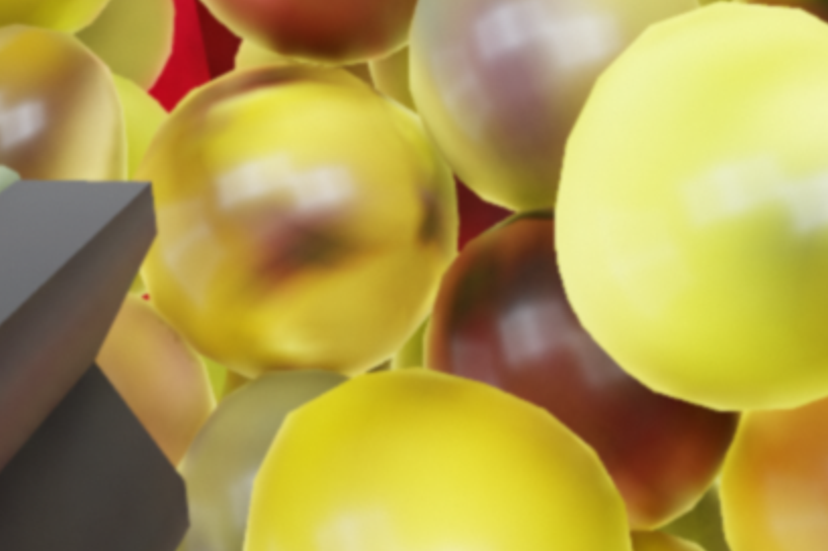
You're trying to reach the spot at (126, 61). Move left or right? For the spot at (126, 61), it's left.
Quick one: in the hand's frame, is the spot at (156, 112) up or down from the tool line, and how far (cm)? The gripper should go 1.2 centimetres down.
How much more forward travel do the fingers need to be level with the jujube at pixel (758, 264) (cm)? 2.8 centimetres forward.
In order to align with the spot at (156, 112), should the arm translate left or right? Left, I think.
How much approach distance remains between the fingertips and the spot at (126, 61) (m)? The spot at (126, 61) is 0.121 metres ahead.
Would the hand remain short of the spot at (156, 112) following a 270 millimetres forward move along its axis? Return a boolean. False
